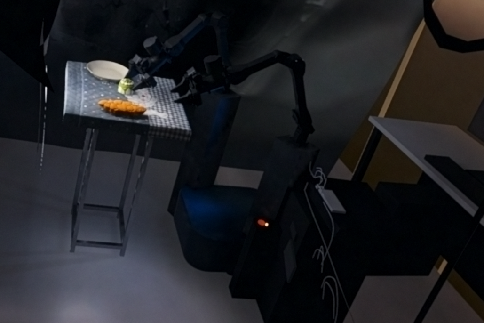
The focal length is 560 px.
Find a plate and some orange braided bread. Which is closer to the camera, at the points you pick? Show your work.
Plate: pixel (117, 75), depth ≈ 255.7 cm
Orange braided bread: pixel (120, 109), depth ≈ 219.5 cm
Compare the depths: 219.5 < 255.7
Closer: orange braided bread
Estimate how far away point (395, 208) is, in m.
2.773
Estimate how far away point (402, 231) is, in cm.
219.7
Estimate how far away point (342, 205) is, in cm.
226.3
